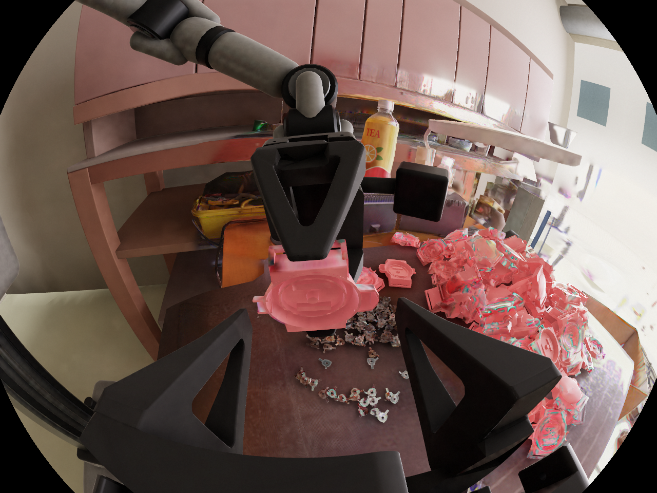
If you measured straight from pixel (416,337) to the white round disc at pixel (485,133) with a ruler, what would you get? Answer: Around 0.120 m.
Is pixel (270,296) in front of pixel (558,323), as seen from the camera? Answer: Yes.
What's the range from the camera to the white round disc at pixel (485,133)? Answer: Around 0.112 m.
